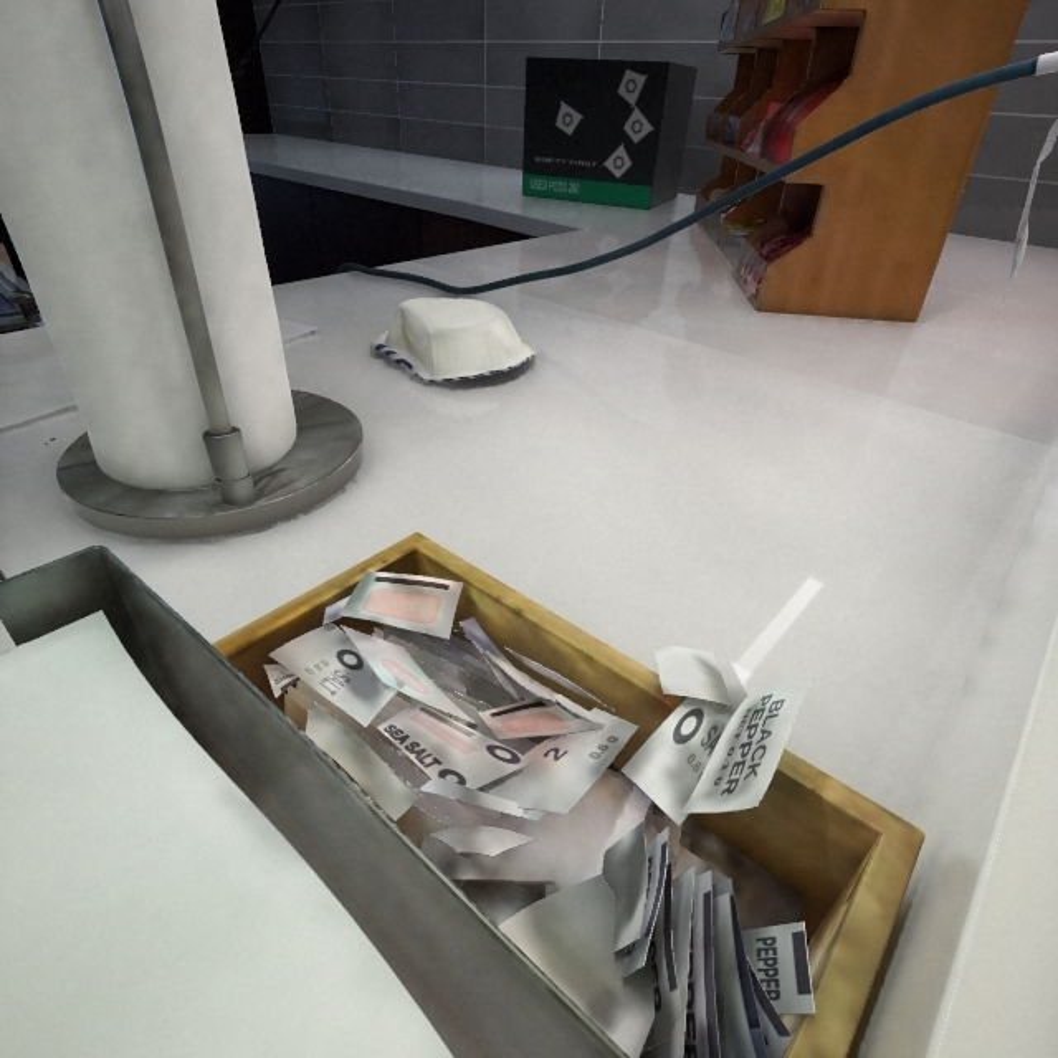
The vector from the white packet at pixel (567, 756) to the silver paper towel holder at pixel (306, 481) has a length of 24.3 centimeters.
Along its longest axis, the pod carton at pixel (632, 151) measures 36.1 centimeters.
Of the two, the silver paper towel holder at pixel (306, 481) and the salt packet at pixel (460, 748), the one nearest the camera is the salt packet.
